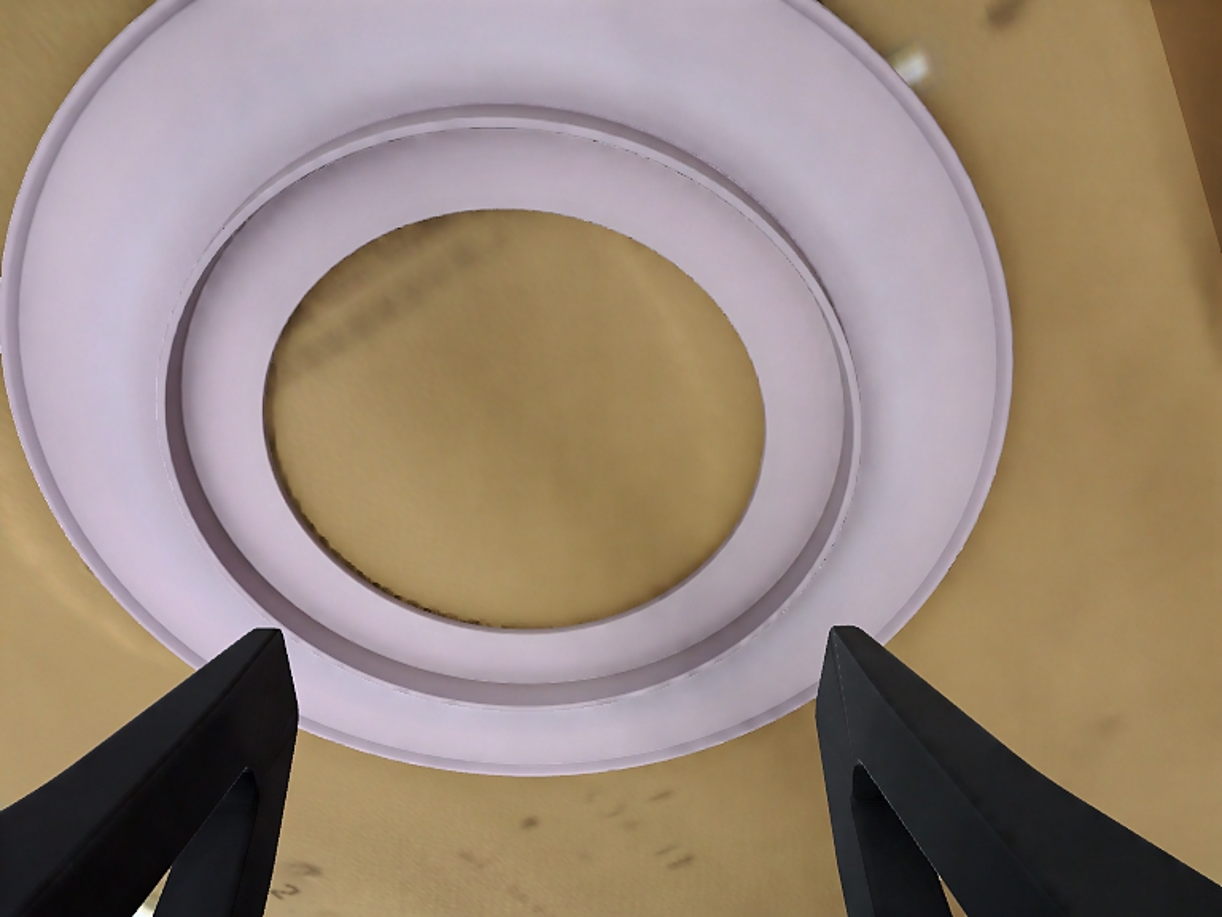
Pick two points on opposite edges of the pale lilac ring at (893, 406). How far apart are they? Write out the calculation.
Real size: about 19.6 cm
Edge pixels: (6, 388), (1011, 388)
Apparent size = 1011 - 6 = 1005 px
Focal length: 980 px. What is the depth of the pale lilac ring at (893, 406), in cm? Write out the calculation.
Distance = focal length * real size / apparent size = 980 * 19.6 / 1005 = 19.1 cm
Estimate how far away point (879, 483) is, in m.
0.20
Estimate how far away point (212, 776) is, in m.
0.09
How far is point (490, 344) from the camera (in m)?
0.19
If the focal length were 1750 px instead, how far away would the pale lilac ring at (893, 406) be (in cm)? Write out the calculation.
Distance = focal length * real size / apparent size = 1750 * 19.6 / 1005 = 34.1 cm
